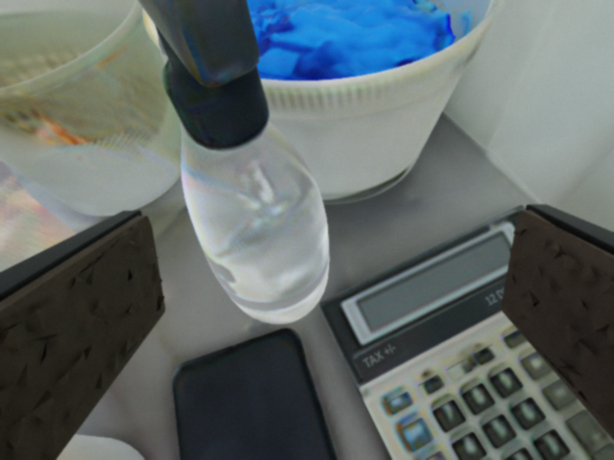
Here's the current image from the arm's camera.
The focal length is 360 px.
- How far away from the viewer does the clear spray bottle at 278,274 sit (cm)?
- Approximately 16.8cm.
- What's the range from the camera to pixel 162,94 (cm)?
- Approximately 25.8cm.
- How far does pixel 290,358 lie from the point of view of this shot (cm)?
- Approximately 21.5cm.
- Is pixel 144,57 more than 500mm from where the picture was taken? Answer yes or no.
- No.
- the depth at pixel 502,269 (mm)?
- Approximately 224mm.
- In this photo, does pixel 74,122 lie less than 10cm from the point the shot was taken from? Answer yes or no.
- No.
